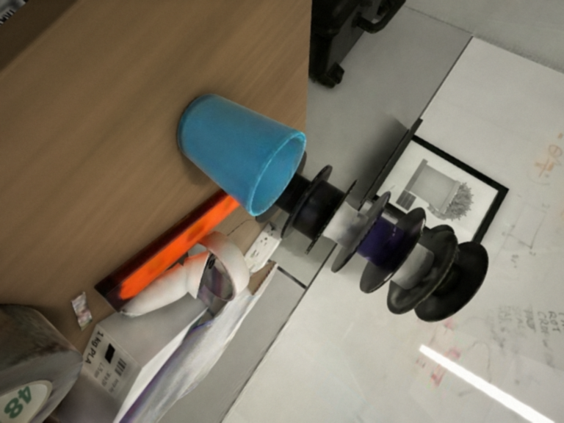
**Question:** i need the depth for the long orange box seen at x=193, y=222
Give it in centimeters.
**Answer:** Approximately 25.9 centimeters.

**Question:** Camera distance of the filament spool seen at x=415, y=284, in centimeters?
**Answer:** Approximately 43.7 centimeters.

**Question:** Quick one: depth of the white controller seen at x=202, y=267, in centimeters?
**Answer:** Approximately 26.0 centimeters.

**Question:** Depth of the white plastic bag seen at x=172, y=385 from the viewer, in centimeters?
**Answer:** Approximately 32.0 centimeters.

